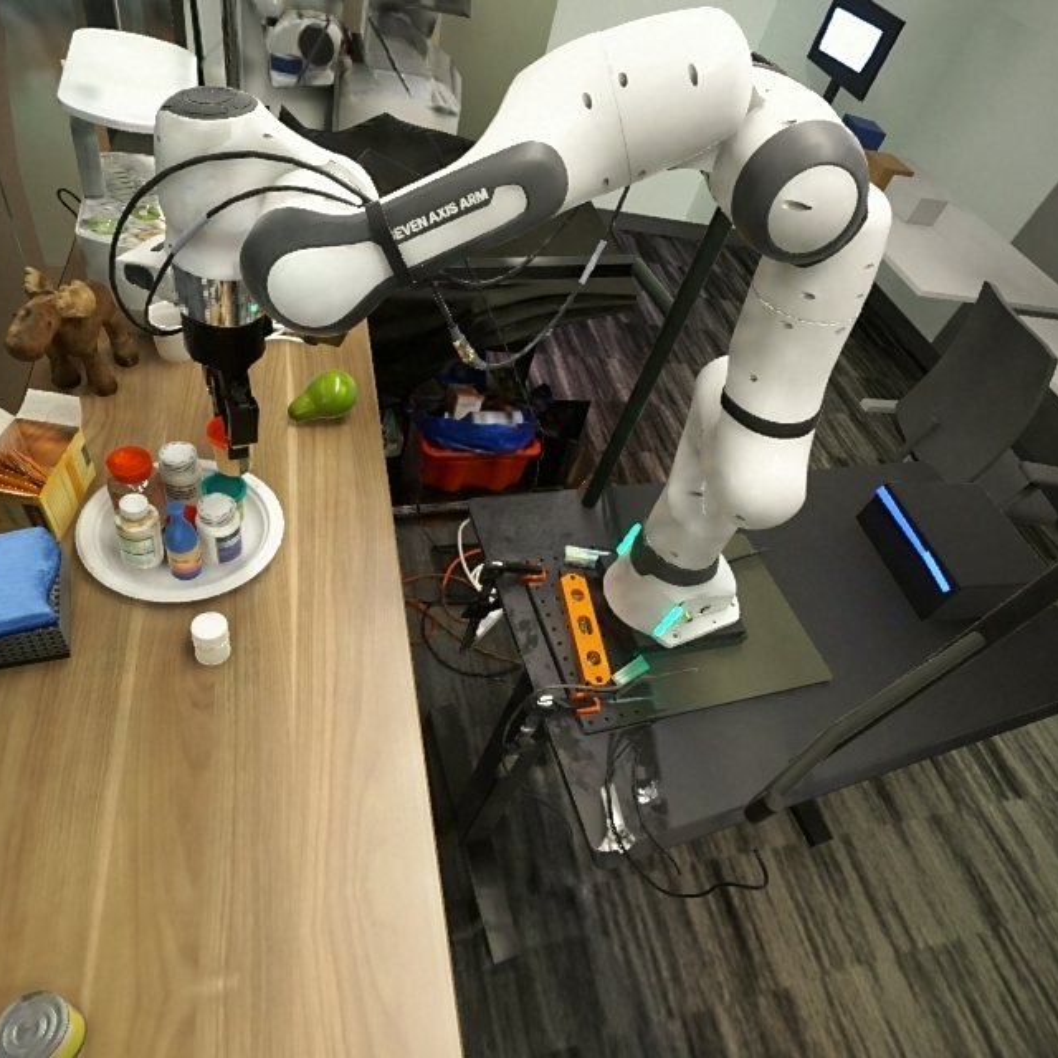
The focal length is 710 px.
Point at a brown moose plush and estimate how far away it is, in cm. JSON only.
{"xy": [68, 316], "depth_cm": 83.2}
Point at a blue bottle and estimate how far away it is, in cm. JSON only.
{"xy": [177, 554], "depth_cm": 77.0}
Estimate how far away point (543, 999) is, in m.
1.561
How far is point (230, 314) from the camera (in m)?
0.634
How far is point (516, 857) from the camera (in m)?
1.740
